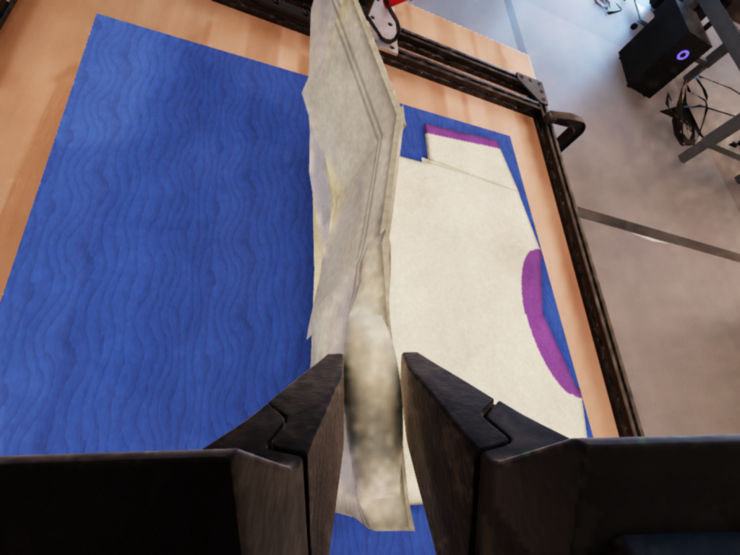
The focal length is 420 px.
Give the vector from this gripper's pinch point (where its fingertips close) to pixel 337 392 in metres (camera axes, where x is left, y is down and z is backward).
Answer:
(0.007, -0.003, 0.026)

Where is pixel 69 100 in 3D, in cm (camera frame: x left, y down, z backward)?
(23.5, -13.8, -32.6)

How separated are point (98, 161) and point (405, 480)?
33.1 cm

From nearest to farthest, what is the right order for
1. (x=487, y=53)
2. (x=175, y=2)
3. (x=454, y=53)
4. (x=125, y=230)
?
(x=125, y=230) → (x=175, y=2) → (x=454, y=53) → (x=487, y=53)

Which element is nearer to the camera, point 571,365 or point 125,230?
point 125,230

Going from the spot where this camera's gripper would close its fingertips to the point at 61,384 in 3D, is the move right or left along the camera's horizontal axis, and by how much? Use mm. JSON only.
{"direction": "left", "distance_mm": 183}

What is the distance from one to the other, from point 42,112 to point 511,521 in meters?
0.518

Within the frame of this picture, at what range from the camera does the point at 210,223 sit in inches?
12.96

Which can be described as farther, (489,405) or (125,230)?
(125,230)

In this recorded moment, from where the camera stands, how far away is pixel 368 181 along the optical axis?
19.2 cm

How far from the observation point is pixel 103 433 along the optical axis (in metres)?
0.246

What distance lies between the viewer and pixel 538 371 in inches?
15.35

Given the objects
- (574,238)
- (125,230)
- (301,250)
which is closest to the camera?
(125,230)

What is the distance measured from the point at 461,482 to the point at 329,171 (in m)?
0.211

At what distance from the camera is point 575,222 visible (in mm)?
631

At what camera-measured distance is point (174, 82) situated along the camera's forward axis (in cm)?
37.3

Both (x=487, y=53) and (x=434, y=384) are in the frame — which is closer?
(x=434, y=384)

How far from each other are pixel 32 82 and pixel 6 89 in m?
0.023

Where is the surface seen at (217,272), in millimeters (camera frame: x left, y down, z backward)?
(115, -4, -315)

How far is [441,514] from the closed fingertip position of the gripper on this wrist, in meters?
0.041

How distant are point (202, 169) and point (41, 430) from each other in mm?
213

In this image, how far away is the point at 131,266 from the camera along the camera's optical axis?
0.292m

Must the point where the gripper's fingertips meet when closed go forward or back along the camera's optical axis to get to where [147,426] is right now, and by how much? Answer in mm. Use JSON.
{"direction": "forward", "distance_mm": 148}

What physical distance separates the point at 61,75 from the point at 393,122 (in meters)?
0.424

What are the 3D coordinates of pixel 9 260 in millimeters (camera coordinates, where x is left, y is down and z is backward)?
(292, -14, -338)

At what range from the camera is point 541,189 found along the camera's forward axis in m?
0.667

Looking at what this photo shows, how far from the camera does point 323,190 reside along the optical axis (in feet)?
0.841
